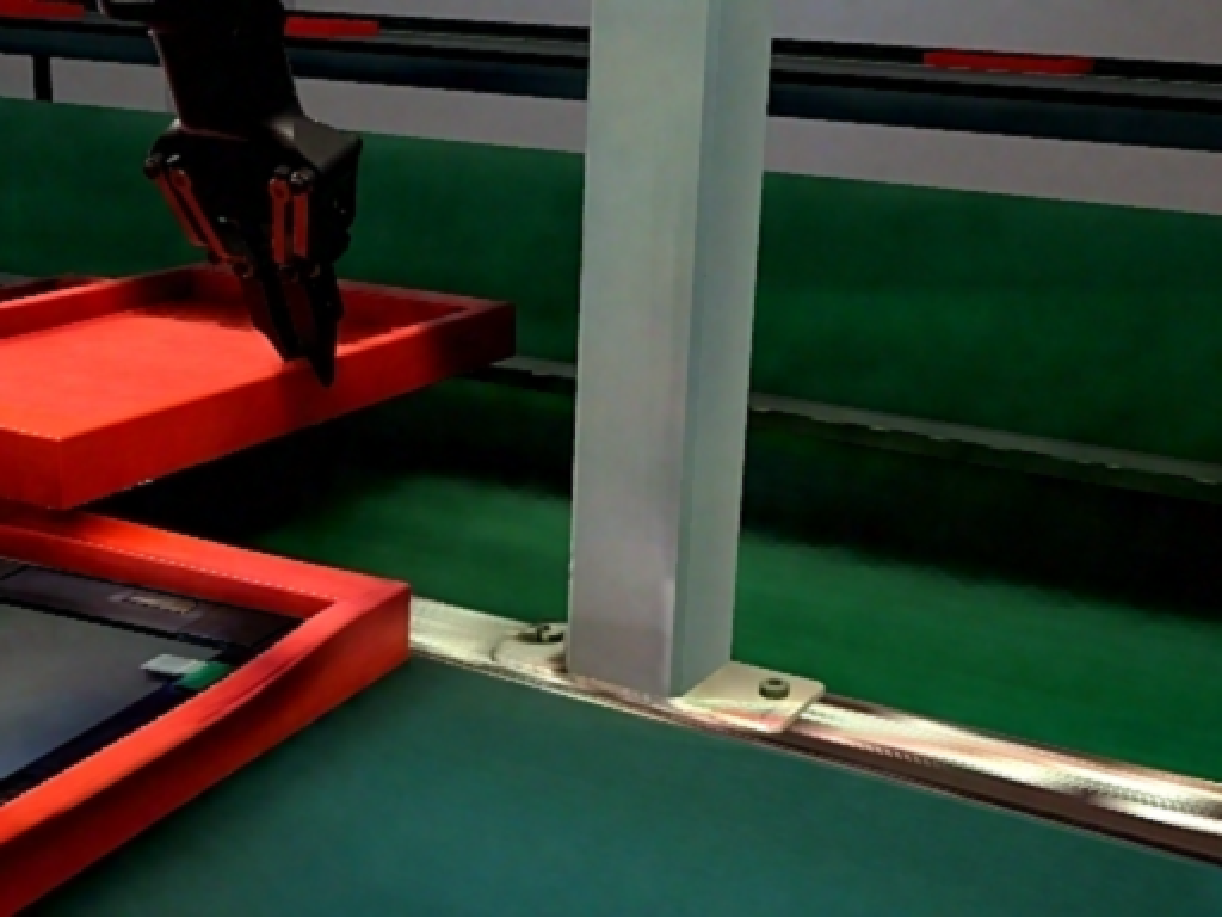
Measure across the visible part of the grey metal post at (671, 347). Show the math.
Physical span ~ 6.1 cm
Edge pixels: (577, 344), (751, 351)
Span in pixels = sqrt((751 - 577)**2 + (351 - 344)**2) = 174 px
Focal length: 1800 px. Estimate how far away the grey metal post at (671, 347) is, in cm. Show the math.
Depth = focal length * physical span / span in pixels = 1800 * 6.1 / 174 = 63.1 cm
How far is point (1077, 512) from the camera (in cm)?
88.4
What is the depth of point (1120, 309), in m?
1.358
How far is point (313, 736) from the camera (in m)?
0.603
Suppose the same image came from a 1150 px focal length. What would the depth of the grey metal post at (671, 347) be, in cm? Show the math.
Depth = focal length * physical span / span in pixels = 1150 * 6.1 / 174 = 40.3 cm
